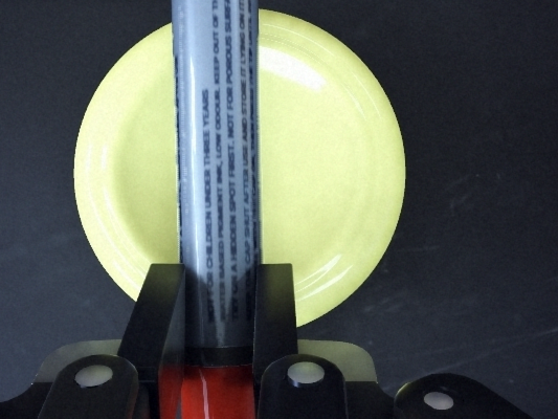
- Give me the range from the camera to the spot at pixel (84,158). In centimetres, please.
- It's roughly 17.8 centimetres from the lens.
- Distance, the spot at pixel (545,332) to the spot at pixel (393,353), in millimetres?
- It's about 57 millimetres.
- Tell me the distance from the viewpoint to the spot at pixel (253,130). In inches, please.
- About 5.7 inches.
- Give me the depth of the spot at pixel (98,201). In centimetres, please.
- It's about 17.6 centimetres away.
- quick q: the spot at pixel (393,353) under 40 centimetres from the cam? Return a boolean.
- true
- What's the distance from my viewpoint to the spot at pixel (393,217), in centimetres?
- Its depth is about 17.9 centimetres.
